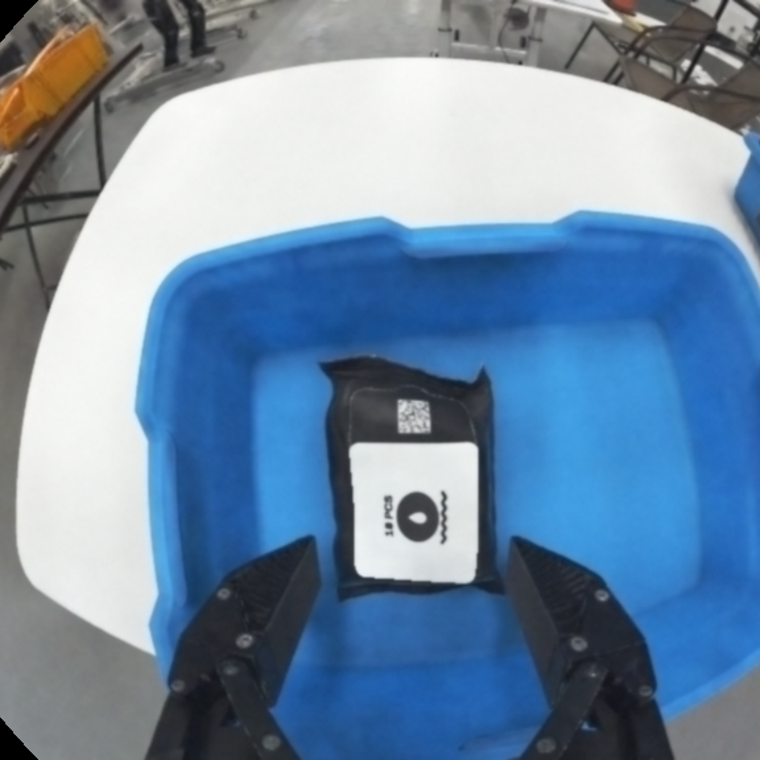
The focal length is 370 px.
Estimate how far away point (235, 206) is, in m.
0.249
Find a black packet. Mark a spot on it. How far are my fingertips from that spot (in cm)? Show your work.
Where the fingertips would meet: at (413, 548), depth ≈ 15.3 cm
Black packet: at (389, 535), depth ≈ 15.5 cm
Ahead = object depth − fingertip depth = 15.5 − 15.3 = 0.2 cm
Right of the fingertips ≈ -1.0 cm
Down from the fingertips ≈ -0.6 cm
Total distance = √(ahead² + right² + down²) = √(0.2² + (-1.0)² + (-0.6)²) = 1.2 cm
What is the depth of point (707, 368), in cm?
17.8
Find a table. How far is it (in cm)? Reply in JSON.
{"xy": [521, 17], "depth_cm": 83.0}
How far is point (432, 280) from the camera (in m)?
0.173
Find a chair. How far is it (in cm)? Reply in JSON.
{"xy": [734, 112], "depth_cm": 75.5}
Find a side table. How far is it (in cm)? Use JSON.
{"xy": [79, 194], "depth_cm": 60.8}
